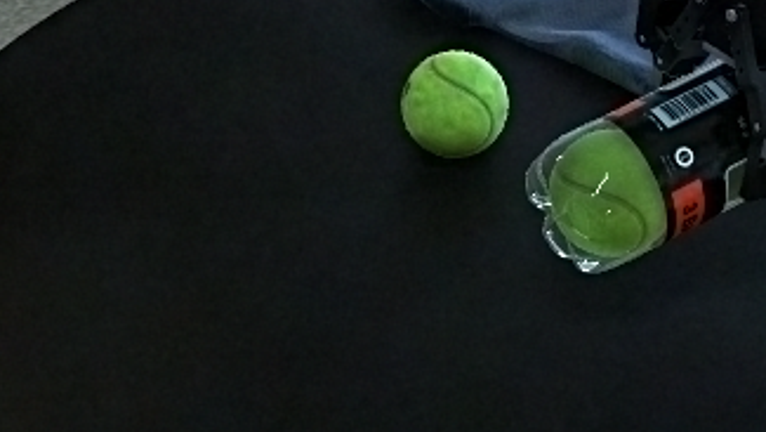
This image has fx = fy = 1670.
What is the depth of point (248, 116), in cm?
109.7
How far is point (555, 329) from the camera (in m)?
0.913
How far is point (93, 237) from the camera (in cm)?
98.9
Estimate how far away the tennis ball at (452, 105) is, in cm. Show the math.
True span: about 6.6 cm
Endpoints: (401, 105), (509, 105)
Apparent span = 509 - 401 = 108 px
Depth = focal length * true span / apparent span = 1670 * 6.6 / 108 = 102.1 cm
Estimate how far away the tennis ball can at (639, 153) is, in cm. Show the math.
True span: about 7.3 cm
Endpoints: (618, 109), (679, 235)
Apparent span = sqrt((679 - 618)^2 + (235 - 109)^2) = 140 px
Depth = focal length * true span / apparent span = 1670 * 7.3 / 140 = 87.1 cm
